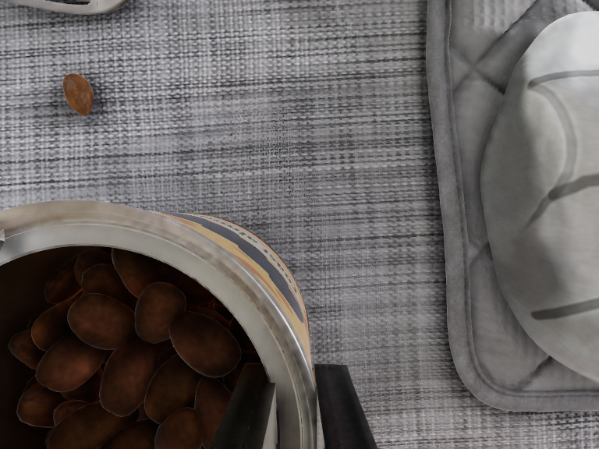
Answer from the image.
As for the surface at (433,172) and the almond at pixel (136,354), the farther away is the surface at (433,172).
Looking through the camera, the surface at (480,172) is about fifteen centimetres away.
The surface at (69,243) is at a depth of six centimetres.
